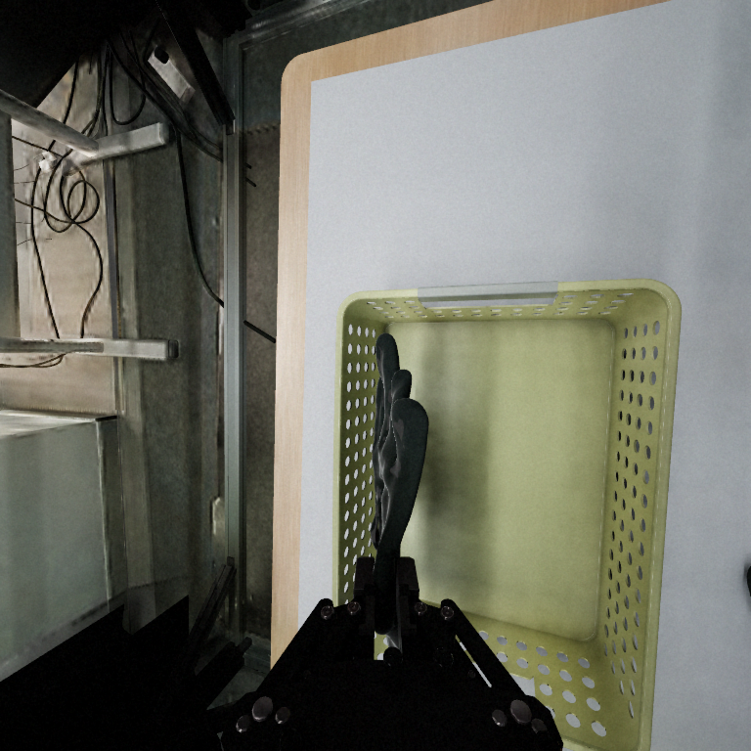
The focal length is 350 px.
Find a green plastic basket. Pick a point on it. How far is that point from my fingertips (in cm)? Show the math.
Where the fingertips would meet: at (384, 564), depth ≈ 16.6 cm
Green plastic basket: at (482, 546), depth ≈ 30.8 cm
Ahead = object depth − fingertip depth = 30.8 − 16.6 = 14.2 cm
Right of the fingertips ≈ 9.0 cm
Down from the fingertips ≈ 6.0 cm
Straight-line distance = √(ahead² + right² + down²) = √(14.2² + 9.0² + 6.0²) = 17.9 cm
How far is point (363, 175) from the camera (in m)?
0.33
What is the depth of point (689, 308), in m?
0.25
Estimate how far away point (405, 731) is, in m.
0.09
